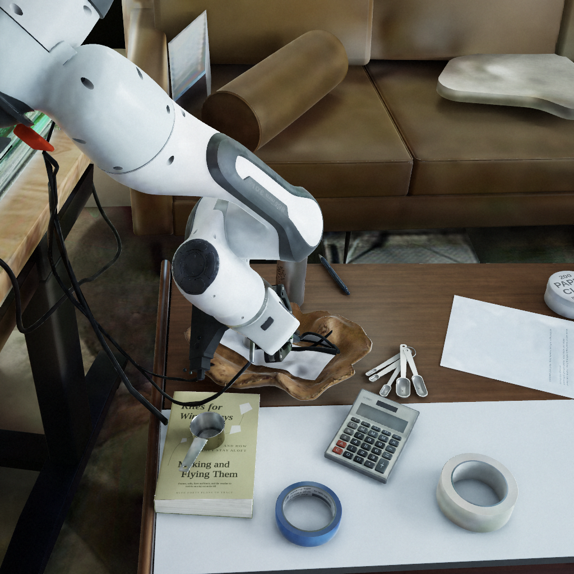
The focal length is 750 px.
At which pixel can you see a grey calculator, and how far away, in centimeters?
(375, 432), 119.5 centimeters

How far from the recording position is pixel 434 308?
4.836 feet

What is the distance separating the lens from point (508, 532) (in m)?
1.08

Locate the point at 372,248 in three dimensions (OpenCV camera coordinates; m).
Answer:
(0.258, -0.116, 2.281)

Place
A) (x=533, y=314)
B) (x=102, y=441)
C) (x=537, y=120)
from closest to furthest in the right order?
(x=533, y=314) → (x=102, y=441) → (x=537, y=120)

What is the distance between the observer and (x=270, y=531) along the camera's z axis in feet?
3.49

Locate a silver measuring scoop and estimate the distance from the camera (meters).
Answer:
[211, 438], 1.100 meters

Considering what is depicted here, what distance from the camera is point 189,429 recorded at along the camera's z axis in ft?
3.79

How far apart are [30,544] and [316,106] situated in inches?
53.57

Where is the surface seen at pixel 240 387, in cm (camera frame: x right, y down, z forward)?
(-7.5, 16.2, 122.0)

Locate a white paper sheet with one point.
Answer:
(478,336)

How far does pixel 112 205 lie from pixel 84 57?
1.73 m

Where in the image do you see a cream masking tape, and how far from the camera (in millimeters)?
(459,517), 1073 millimeters

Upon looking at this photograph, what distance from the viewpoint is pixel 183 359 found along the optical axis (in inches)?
52.15

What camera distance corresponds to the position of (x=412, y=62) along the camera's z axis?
2450 mm

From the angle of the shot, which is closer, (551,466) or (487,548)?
(487,548)

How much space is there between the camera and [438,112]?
2.15 meters

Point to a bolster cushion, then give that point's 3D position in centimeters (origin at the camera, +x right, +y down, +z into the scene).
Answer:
(319,66), at (8.7, -58.4, 200.1)

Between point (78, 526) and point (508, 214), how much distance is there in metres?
1.37

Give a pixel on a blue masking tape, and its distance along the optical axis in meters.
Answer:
[283, 501], 1.074 meters

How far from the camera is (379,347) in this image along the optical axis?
137.6 centimetres

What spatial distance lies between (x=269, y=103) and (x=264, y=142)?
9.4cm

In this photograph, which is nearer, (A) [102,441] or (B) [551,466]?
(B) [551,466]
